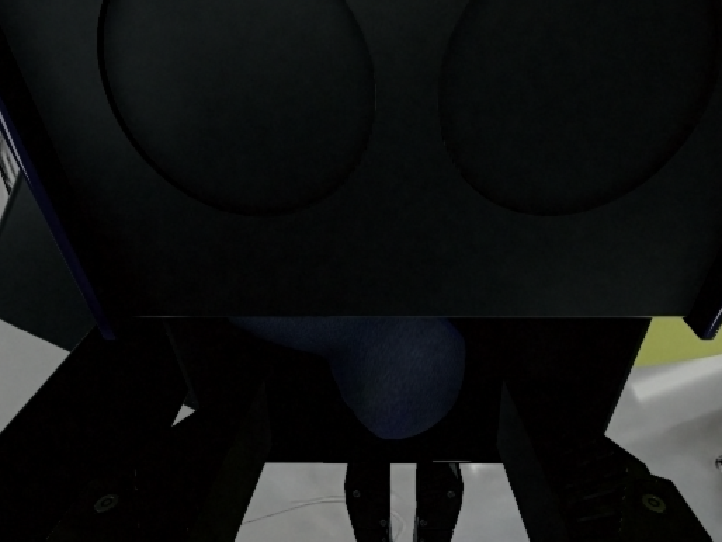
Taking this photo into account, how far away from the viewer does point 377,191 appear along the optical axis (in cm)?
15.2

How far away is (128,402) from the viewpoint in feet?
1.843

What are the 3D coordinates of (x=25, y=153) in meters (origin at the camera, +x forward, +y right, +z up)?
(0.143, -0.103, 0.036)

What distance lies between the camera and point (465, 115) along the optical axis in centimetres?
13.9

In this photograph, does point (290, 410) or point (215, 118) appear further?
point (290, 410)

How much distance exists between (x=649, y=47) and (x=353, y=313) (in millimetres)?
135

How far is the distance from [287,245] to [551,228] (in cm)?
9.8

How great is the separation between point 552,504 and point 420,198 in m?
0.099

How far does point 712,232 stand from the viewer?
15.1 centimetres

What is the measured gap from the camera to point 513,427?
0.126 m

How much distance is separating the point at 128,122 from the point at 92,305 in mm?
72

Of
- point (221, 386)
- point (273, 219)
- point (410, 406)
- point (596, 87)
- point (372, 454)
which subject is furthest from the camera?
point (221, 386)

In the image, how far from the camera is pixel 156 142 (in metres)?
0.152

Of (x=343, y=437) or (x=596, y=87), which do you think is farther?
(x=343, y=437)

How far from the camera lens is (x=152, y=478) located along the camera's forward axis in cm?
10.8

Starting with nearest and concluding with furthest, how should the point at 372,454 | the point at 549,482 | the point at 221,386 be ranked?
the point at 549,482 → the point at 372,454 → the point at 221,386

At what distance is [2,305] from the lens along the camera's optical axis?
2.691ft

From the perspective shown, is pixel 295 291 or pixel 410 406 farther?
pixel 410 406

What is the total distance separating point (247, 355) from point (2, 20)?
20.6cm

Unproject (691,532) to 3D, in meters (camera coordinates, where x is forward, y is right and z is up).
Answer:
(0.085, 0.068, -0.054)

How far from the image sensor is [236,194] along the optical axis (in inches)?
6.31

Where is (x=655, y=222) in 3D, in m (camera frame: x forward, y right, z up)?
(0.150, 0.106, 0.017)

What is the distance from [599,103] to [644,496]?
0.111 meters
